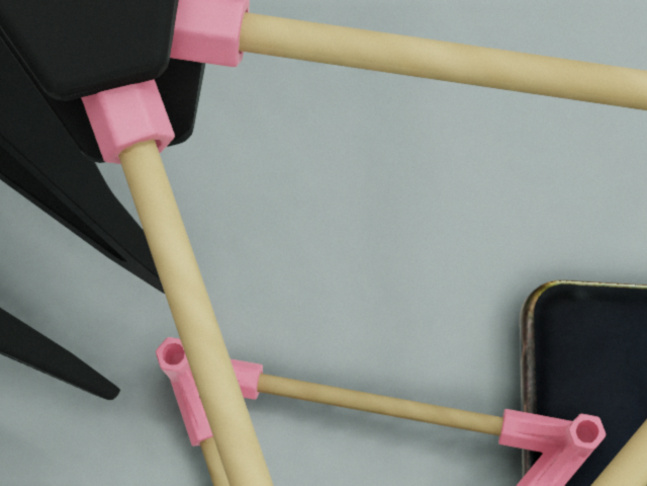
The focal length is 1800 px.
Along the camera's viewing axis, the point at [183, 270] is 0.21 metres out.
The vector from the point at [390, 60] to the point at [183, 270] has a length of 0.04 metres.
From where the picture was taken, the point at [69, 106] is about 0.24 metres away.
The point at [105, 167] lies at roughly 0.48 metres from the camera.
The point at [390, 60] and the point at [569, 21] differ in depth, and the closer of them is the point at [390, 60].
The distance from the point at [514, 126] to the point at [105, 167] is 0.11 metres.
